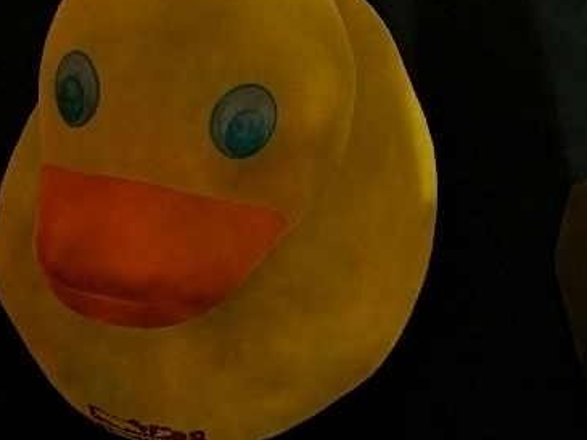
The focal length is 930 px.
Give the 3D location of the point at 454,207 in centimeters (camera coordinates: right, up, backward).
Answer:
(2.6, 0.2, -14.9)

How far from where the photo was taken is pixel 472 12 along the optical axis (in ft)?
0.545

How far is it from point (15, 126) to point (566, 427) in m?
0.099

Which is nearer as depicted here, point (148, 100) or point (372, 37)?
point (148, 100)

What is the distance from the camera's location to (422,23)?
0.165 metres

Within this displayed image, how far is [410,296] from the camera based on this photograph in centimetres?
12.5

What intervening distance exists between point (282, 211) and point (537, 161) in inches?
2.86

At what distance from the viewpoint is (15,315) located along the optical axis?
0.403ft

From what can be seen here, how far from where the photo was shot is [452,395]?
5.38 inches

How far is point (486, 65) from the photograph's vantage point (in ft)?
0.529

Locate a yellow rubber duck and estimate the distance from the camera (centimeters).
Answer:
[216,341], 11.1 centimeters

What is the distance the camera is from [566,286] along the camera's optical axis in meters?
0.095

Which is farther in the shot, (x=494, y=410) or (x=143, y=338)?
(x=494, y=410)

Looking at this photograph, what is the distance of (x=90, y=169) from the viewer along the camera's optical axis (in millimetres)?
88

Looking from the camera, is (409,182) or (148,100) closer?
(148,100)

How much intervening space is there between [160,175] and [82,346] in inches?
1.43

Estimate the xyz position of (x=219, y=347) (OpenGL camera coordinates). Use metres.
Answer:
(-0.009, -0.015, -0.111)
